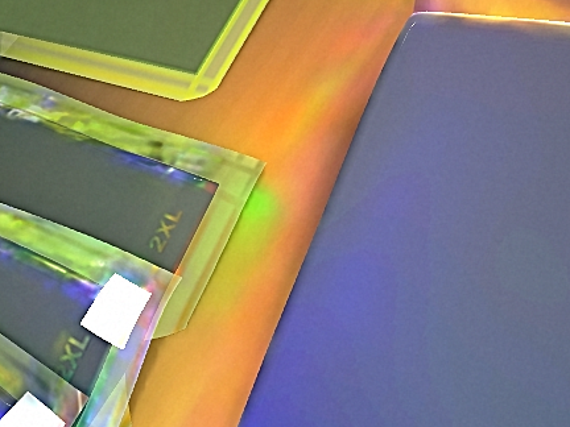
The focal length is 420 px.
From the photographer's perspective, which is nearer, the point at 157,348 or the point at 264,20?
the point at 157,348

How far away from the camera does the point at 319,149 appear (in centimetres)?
32.6

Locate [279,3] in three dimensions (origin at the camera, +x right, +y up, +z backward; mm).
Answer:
(-5, 199, -403)

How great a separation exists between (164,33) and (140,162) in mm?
147

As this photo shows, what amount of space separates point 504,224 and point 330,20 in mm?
289

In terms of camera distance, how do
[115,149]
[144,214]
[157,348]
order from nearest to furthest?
[157,348] → [144,214] → [115,149]

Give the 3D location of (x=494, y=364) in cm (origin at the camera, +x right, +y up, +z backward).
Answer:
(6.5, -4.7, -12.8)

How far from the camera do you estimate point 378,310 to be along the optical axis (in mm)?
146

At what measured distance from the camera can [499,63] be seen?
0.593ft

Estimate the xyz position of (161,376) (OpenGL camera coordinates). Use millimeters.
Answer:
(-84, -111, -292)

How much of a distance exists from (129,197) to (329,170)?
0.158 metres

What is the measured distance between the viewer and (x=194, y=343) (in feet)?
0.966

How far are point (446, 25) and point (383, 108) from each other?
0.180 ft

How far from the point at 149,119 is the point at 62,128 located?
79 mm

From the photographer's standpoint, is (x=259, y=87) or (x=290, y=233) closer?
(x=290, y=233)

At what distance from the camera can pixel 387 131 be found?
0.587 ft

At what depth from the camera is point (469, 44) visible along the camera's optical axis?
188 mm

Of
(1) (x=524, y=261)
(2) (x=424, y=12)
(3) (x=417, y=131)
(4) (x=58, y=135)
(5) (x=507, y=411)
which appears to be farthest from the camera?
(4) (x=58, y=135)

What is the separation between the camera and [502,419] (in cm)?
12.0

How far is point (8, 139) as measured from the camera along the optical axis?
0.408 m

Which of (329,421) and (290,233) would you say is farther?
(290,233)

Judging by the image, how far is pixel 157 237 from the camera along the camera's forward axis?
0.318 metres

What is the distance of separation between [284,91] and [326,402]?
277 millimetres
